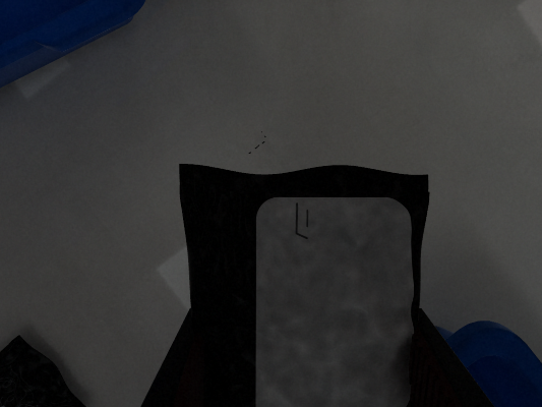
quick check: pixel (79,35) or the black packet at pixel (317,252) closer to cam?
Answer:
The black packet at pixel (317,252)
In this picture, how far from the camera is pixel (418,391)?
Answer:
4.9 inches
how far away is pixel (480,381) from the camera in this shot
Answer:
12.6 inches
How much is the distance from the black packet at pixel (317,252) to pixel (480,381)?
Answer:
10.8 inches
